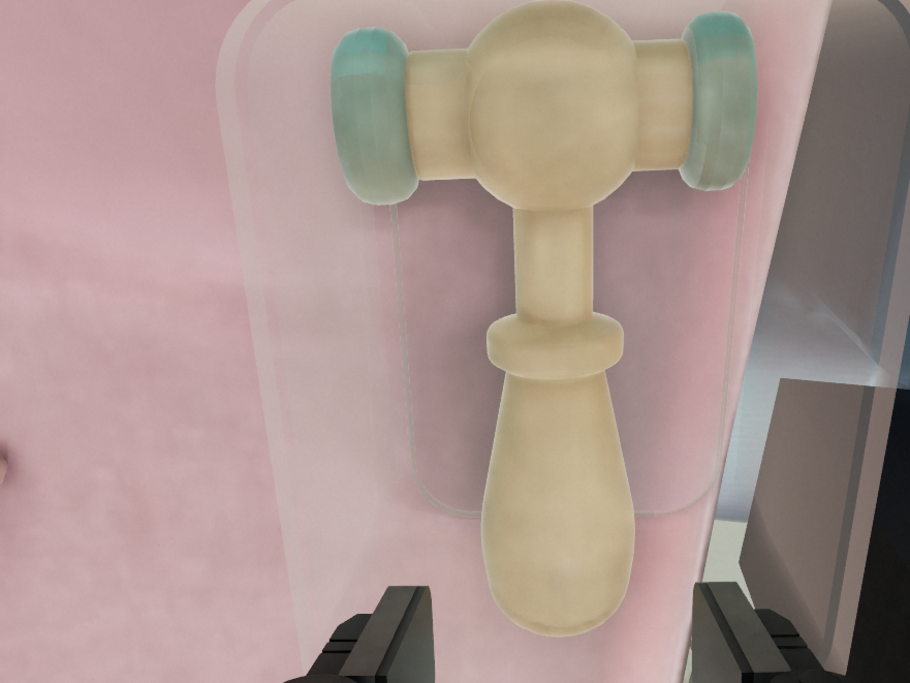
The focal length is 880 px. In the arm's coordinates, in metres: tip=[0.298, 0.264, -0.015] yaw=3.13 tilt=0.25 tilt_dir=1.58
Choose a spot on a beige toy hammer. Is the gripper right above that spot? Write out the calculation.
Beige toy hammer: at (552, 521)
Spot straight below the gripper: (559, 551)
Gap right in the image ≈ -0.001 m
Gap up in the image ≈ 0.007 m
Image right, in the arm's axes = (cos(yaw), sin(yaw)) = (cos(3.13), sin(3.13)) = (-1.000, 0.012)
Image up, in the arm's axes = (-sin(yaw), cos(yaw)) = (-0.012, -1.000)
Move = gap right × image right + gap up × image up = -0.001 × (-1.000, 0.012) + 0.007 × (-0.012, -1.000) = (0.001, -0.007) m
New position = tip + move = (0.298, 0.264) + (0.001, -0.007) = (0.299, 0.257) m
Length of the move = √(0.001² + (-0.007)²) = 0.007 m
Lined up (within 0.02 m)? 0.007 < 0.02, so yes
